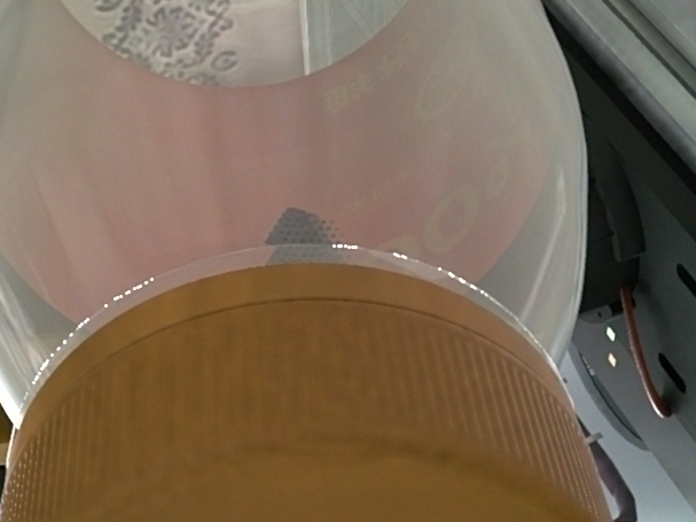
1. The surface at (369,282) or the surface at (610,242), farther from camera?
The surface at (610,242).
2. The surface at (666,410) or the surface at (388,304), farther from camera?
The surface at (666,410).
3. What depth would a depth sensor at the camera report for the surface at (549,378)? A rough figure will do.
0.09 metres.
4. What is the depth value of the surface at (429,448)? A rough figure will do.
0.08 metres.
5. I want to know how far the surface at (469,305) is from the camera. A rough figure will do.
0.09 metres.
